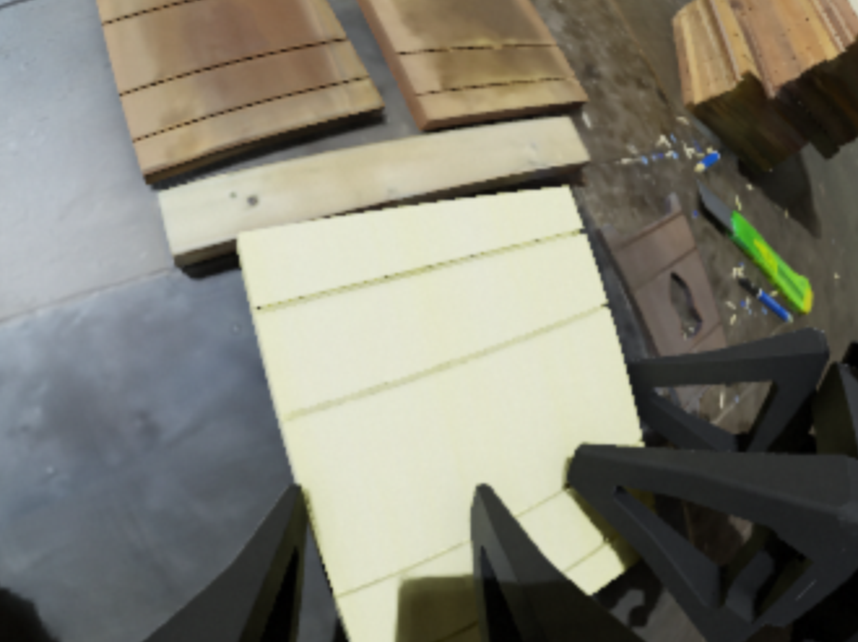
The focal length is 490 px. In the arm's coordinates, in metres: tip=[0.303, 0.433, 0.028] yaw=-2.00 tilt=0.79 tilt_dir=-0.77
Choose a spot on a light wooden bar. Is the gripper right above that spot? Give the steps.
Light wooden bar: at (479, 165)
Where the gripper would land: (380, 496)
Offset right in the image ≈ 0.070 m
Offset up in the image ≈ 0.135 m
Image right, in the arm's axes = (cos(yaw), sin(yaw)) = (cos(-2.00), sin(-2.00)) = (-0.416, -0.909)
Image up, in the arm's axes = (-sin(yaw), cos(yaw)) = (0.909, -0.416)
Move = offset right × image right + offset up × image up = 0.070 × (-0.416, -0.909) + 0.135 × (0.909, -0.416) = (0.094, -0.120) m
Goal = tip + move = (0.303, 0.433) + (0.094, -0.120) = (0.397, 0.313) m
Length of the move = √(0.094² + (-0.120)²) = 0.152 m
Lined up (within 0.02 m)? 0.152 ≥ 0.02, so no
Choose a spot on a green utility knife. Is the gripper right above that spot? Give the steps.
Green utility knife: at (768, 266)
Where the gripper would land: (380, 496)
Offset right in the image ≈ 0.364 m
Offset up in the image ≈ 0.116 m
Image right, in the arm's axes = (cos(yaw), sin(yaw)) = (cos(-2.00), sin(-2.00)) = (-0.416, -0.909)
Image up, in the arm's axes = (-sin(yaw), cos(yaw)) = (0.909, -0.416)
Move = offset right × image right + offset up × image up = 0.364 × (-0.416, -0.909) + 0.116 × (0.909, -0.416) = (-0.046, -0.379) m
Goal = tip + move = (0.303, 0.433) + (-0.046, -0.379) = (0.257, 0.054) m
Length of the move = √((-0.046)² + (-0.379)²) = 0.382 m
Lined up (within 0.02 m)? 0.382 ≥ 0.02, so no
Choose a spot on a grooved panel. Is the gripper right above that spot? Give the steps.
Grooved panel: at (638, 256)
Where the gripper would land: (380, 496)
Offset right in the image ≈ 0.187 m
Offset up in the image ≈ 0.105 m
Image right, in the arm's axes = (cos(yaw), sin(yaw)) = (cos(-2.00), sin(-2.00)) = (-0.416, -0.909)
Image up, in the arm's axes = (-sin(yaw), cos(yaw)) = (0.909, -0.416)
Move = offset right × image right + offset up × image up = 0.187 × (-0.416, -0.909) + 0.105 × (0.909, -0.416) = (0.018, -0.214) m
Goal = tip + move = (0.303, 0.433) + (0.018, -0.214) = (0.321, 0.219) m
Length of the move = √(0.018² + (-0.214)²) = 0.215 m
Lined up (within 0.02 m)? 0.215 ≥ 0.02, so no
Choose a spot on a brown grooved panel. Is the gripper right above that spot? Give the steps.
Brown grooved panel: at (474, 61)
Where the gripper would land: (380, 496)
Offset right in the image ≈ 0.078 m
Offset up in the image ≈ 0.209 m
Image right, in the arm's axes = (cos(yaw), sin(yaw)) = (cos(-2.00), sin(-2.00)) = (-0.416, -0.909)
Image up, in the arm's axes = (-sin(yaw), cos(yaw)) = (0.909, -0.416)
Move = offset right × image right + offset up × image up = 0.078 × (-0.416, -0.909) + 0.209 × (0.909, -0.416) = (0.158, -0.158) m
Goal = tip + move = (0.303, 0.433) + (0.158, -0.158) = (0.461, 0.275) m
Length of the move = √(0.158² + (-0.158)²) = 0.223 m
Lined up (within 0.02 m)? 0.223 ≥ 0.02, so no
